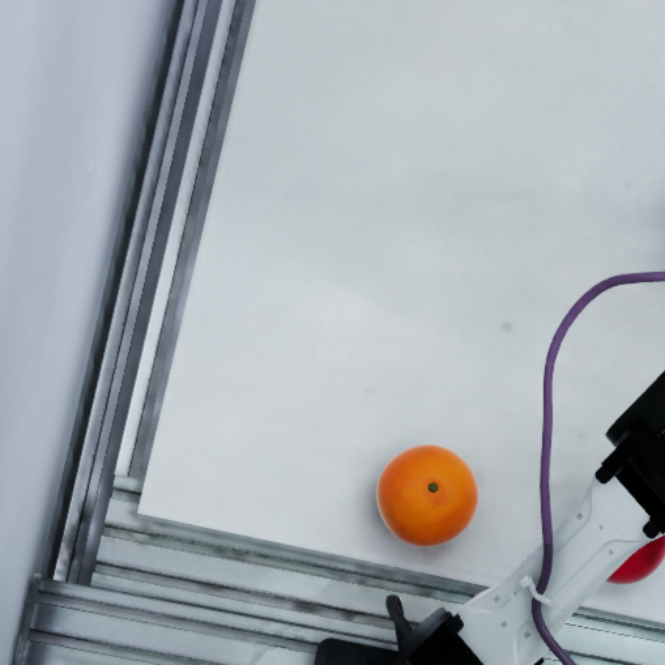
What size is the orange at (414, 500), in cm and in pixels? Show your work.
Physical span ≈ 7.7 cm
Edges: (382, 517), (472, 472)
Span in pixels = √((472 - 382)² + (517 - 472)²) = 101 px
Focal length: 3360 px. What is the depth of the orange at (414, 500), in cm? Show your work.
Distance from the camera = focal length · physical span / span in pixels = 3360 · 7.7 / 101 = 256.2 cm
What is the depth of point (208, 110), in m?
2.714
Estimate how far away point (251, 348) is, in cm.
264.6
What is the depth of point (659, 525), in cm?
231.8
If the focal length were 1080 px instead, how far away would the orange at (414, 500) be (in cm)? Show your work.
Distance from the camera = focal length · physical span / span in pixels = 1080 · 7.7 / 101 = 82.3 cm
